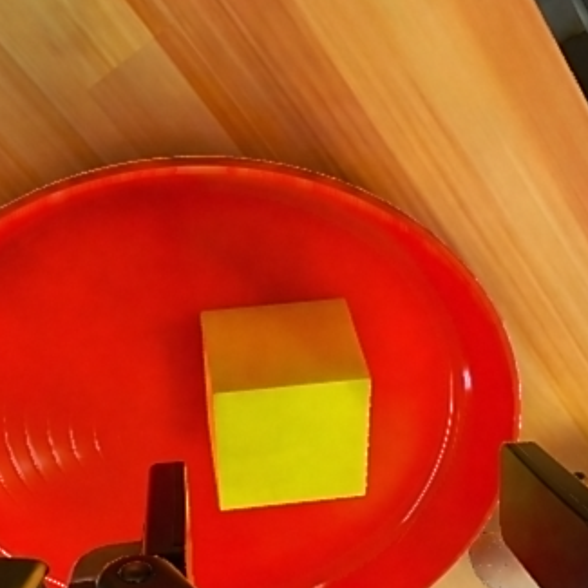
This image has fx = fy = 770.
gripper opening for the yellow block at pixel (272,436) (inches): 1.6
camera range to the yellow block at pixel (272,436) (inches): 7.8
